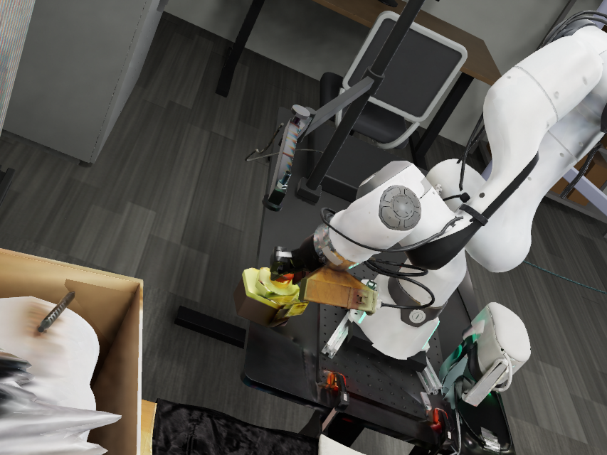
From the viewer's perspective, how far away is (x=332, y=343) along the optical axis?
150.0 cm

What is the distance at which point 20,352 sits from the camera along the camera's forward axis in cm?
73.2

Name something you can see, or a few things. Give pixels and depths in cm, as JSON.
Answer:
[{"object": "dark spiral rod", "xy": [68, 297], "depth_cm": 85.7}]

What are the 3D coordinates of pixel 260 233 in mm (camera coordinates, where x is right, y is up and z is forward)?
(-101, -14, 1772)

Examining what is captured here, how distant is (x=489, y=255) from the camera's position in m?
1.303

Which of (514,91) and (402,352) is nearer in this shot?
(514,91)

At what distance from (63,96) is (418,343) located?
77.49 inches

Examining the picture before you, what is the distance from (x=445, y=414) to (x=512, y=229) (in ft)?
1.378

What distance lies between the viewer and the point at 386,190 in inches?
42.46

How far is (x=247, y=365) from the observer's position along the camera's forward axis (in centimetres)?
139.5

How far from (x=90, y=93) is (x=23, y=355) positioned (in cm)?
233.9

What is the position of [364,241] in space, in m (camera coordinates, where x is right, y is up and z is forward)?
(0.090, -0.020, 1.103)

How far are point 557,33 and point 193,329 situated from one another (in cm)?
177.7

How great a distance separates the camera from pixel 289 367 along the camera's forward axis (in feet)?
4.721

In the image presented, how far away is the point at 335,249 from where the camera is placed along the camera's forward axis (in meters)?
1.155

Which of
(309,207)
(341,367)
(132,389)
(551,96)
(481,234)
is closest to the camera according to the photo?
(132,389)

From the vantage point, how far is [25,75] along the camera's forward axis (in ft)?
9.421

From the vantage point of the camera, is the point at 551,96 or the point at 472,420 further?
the point at 472,420
